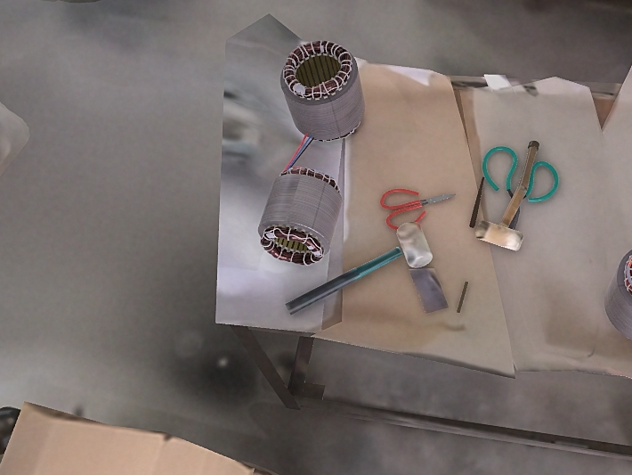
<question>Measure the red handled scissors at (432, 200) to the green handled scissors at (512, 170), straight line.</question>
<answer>0.18 m.</answer>
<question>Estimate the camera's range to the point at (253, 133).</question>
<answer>1.64 m.</answer>
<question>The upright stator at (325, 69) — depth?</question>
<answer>1.55 m.</answer>
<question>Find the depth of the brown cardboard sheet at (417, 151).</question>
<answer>1.54 m.</answer>
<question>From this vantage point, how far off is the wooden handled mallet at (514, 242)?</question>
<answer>1.37 m.</answer>
